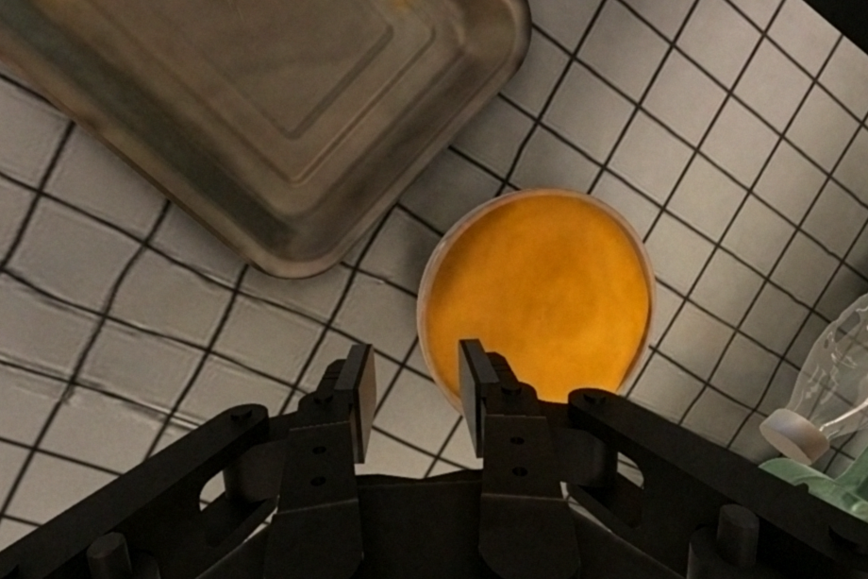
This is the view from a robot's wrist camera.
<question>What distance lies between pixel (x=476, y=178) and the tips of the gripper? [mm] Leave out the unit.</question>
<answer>132</answer>
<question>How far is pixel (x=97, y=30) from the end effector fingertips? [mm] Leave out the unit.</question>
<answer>200</answer>
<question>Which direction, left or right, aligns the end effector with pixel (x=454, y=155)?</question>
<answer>right</answer>
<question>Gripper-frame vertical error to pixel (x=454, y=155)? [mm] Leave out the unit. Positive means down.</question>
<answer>-76</answer>
